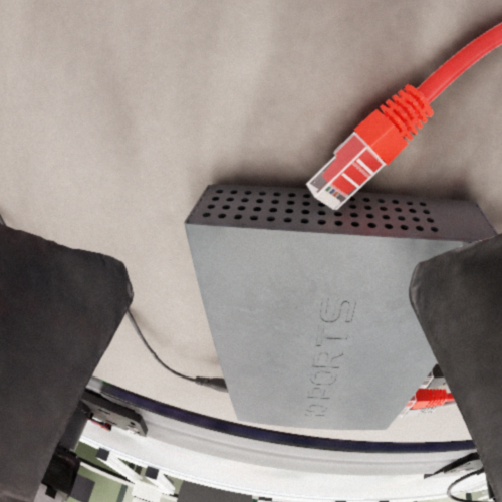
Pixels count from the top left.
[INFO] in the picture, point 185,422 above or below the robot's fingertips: below
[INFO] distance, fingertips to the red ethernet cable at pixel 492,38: 9.0 centimeters
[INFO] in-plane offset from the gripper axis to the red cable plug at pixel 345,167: right: 2.2 centimeters, up: 1.5 centimeters
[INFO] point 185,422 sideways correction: left: 9.4 centimeters
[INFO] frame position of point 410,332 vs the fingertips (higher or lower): lower
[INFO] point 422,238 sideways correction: right: 4.5 centimeters
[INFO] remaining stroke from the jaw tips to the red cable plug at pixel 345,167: 2.1 centimeters
